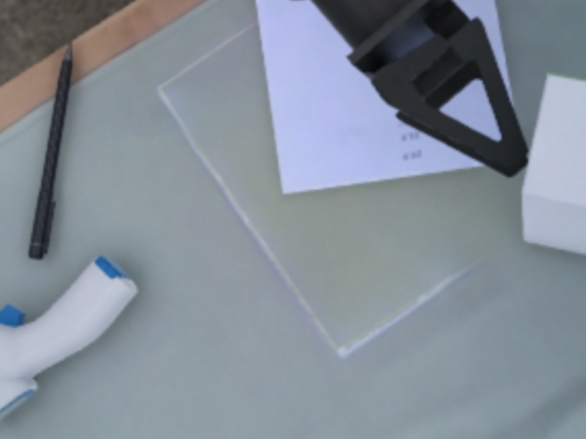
The camera is separated from the black pen seen at (x=38, y=238) by 98.9 centimetres.
The black pen seen at (x=38, y=238) and the spot at (x=44, y=165) are 4.9 centimetres apart.
In terms of distance to the camera, between the spot at (x=452, y=110) and the spot at (x=574, y=213) the larger belongs to the spot at (x=452, y=110).
The scene depth at the spot at (x=316, y=64) is 98.6 centimetres.
